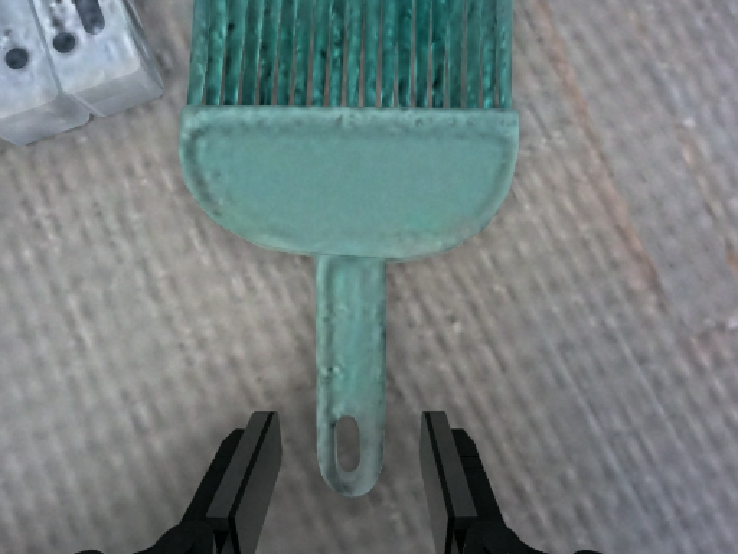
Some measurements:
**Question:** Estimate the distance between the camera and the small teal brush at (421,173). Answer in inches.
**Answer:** 5.1

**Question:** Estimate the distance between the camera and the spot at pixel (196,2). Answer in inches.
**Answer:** 5.4

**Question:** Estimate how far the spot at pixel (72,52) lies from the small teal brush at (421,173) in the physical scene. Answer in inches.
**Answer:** 5.1

